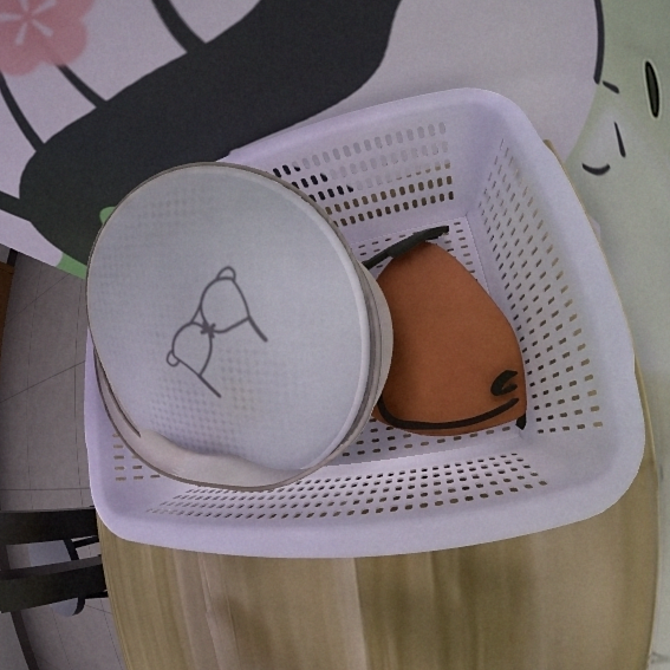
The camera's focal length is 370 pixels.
- what is distance of the white plastic basket at (594, 482) to the camera
- 5.2 inches
- Judging from the image, how far is the white plastic basket at (594, 482) from the white round container at (218, 261)?
- 7.9 inches
- What distance separates the white round container at (218, 261) from the camera?
- 6.3 inches
- the spot at pixel (62, 442) vs the spot at pixel (559, 205), which is further away
- the spot at pixel (62, 442)
